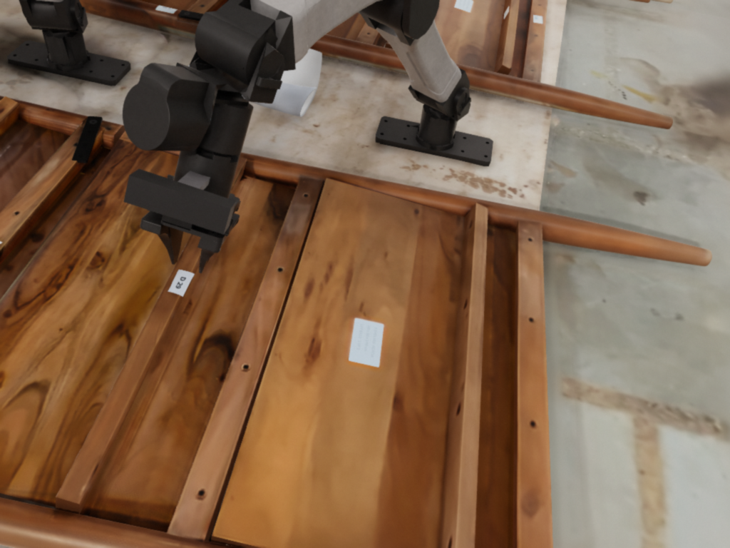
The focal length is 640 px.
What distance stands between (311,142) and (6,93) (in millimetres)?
516

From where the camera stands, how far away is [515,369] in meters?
0.78

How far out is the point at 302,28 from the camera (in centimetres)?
60.6

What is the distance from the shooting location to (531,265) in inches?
34.73

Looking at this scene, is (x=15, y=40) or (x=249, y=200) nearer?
(x=249, y=200)

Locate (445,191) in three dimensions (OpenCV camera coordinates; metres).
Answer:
(0.130, -0.132, 1.029)

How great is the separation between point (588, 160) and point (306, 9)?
2.365 ft

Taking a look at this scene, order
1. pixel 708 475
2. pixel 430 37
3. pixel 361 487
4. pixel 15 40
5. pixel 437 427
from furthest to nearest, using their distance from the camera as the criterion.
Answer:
pixel 15 40 → pixel 430 37 → pixel 708 475 → pixel 437 427 → pixel 361 487

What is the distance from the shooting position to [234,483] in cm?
62.0

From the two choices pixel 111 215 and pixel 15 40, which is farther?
pixel 15 40

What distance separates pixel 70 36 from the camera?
1.08 metres

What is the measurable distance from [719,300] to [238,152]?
0.74 m

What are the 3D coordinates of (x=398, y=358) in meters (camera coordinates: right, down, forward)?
(0.040, 0.100, 0.760)

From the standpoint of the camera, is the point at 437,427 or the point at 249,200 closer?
the point at 437,427

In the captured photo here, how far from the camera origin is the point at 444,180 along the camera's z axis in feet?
3.43

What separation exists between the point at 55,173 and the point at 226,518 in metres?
0.56

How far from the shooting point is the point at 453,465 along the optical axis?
0.67m

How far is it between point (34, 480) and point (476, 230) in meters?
0.60

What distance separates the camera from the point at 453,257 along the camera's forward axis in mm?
891

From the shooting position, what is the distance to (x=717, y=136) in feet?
4.14

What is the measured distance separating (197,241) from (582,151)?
0.73 m

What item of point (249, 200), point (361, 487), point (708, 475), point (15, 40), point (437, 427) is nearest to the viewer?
point (361, 487)

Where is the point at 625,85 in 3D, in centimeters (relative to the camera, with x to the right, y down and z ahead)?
(55.1, -39.7, 135.8)
